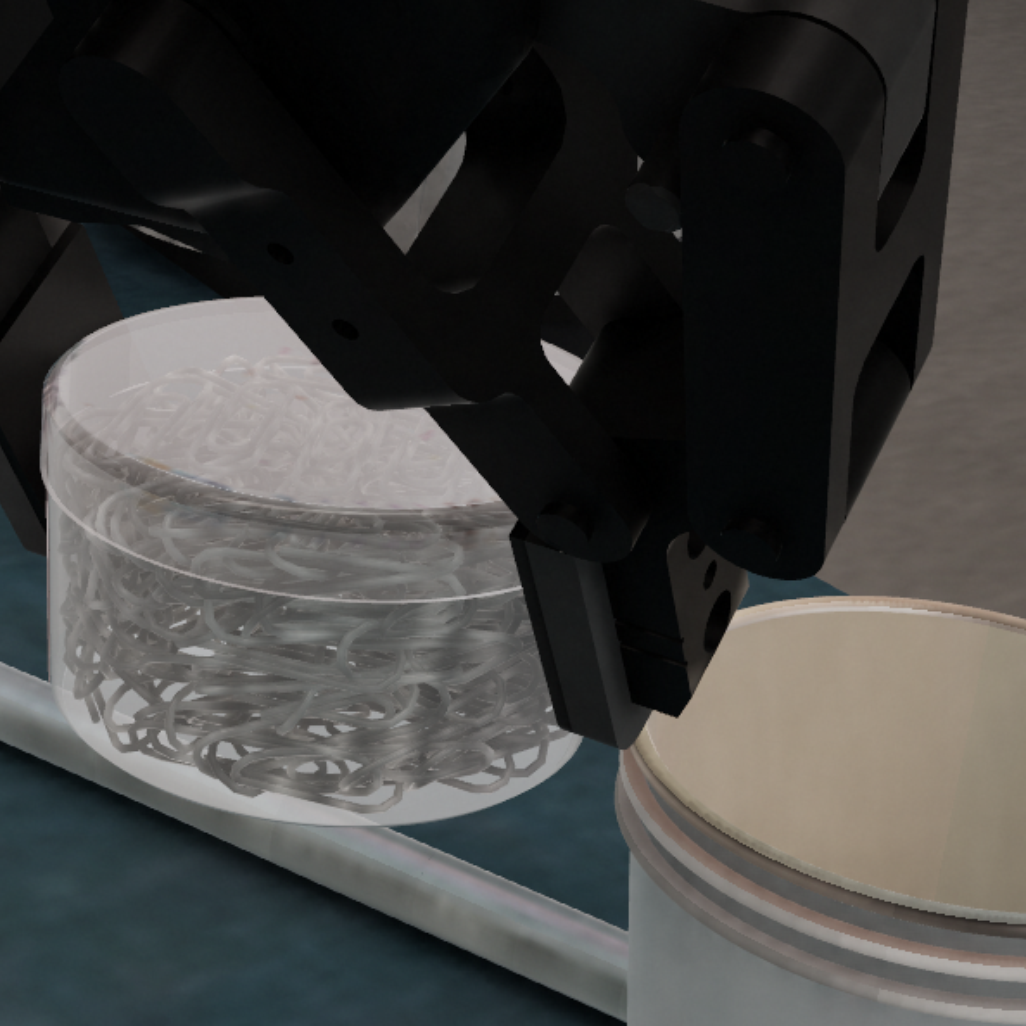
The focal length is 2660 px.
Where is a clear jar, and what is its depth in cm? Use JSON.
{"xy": [144, 672], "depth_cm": 26.5}
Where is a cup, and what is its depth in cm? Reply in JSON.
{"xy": [726, 886], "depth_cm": 29.3}
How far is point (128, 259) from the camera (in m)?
0.712
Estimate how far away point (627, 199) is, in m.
0.193
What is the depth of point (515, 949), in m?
0.419
